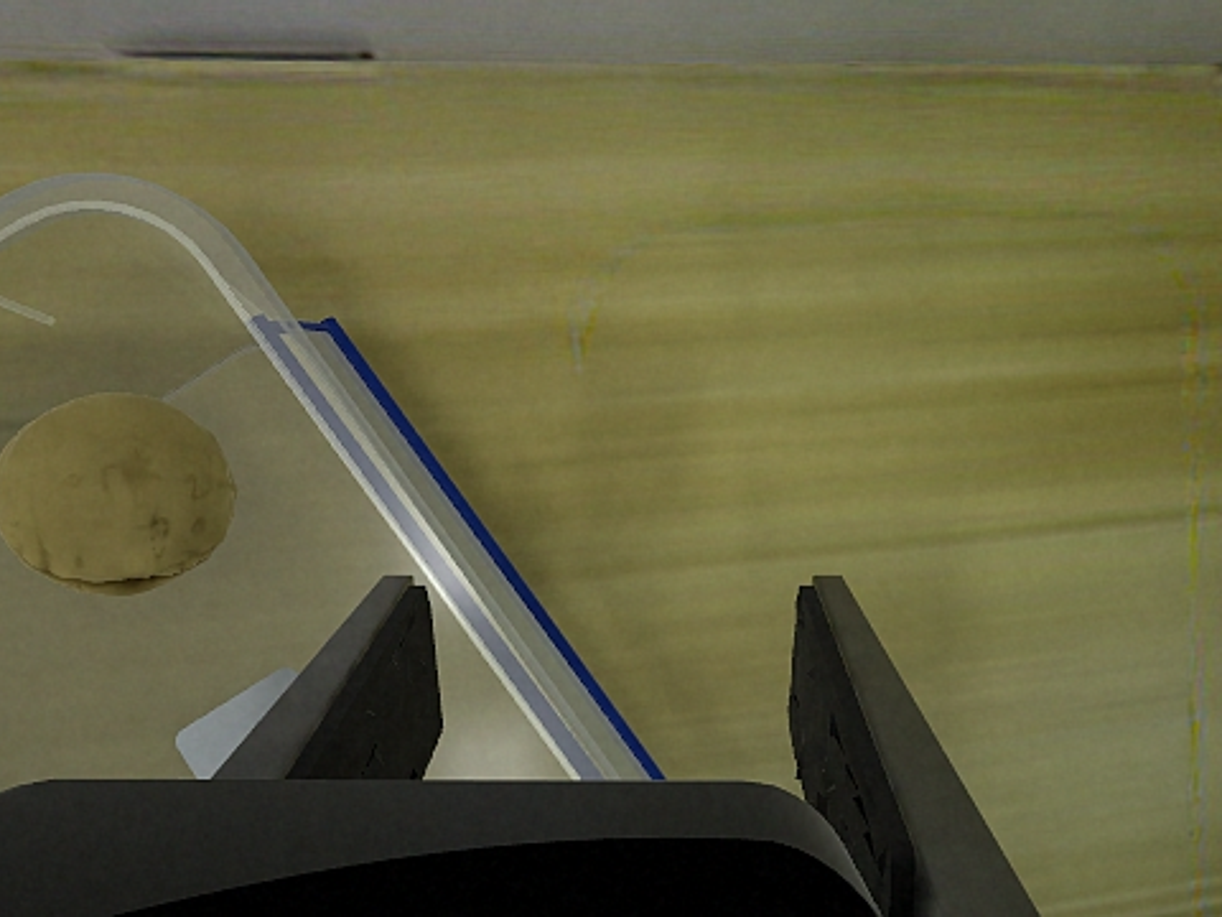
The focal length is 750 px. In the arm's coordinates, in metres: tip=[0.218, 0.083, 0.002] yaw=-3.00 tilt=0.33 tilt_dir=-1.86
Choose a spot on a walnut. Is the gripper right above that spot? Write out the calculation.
Walnut: at (59, 487)
Going straight down, the gripper lands at: (589, 552)
Gap right in the image ≈ -0.095 m
Gap up in the image ≈ 0.022 m
Image right, in the arm's axes = (cos(yaw), sin(yaw)) = (cos(-3.00), sin(-3.00)) = (-0.990, -0.141)
Image up, in the arm's axes = (-sin(yaw), cos(yaw)) = (0.141, -0.990)
Move = gap right * image right + gap up * image up = -0.095 * (-0.990, -0.141) + 0.022 * (0.141, -0.990) = (0.097, -0.008) m
New position = tip + move = (0.218, 0.083) + (0.097, -0.008) = (0.315, 0.075) m
Length of the move = sqrt(0.097^2 + (-0.008)^2) = 0.097 m
Lined up (within 0.02 m)? 0.097 >= 0.02, so no
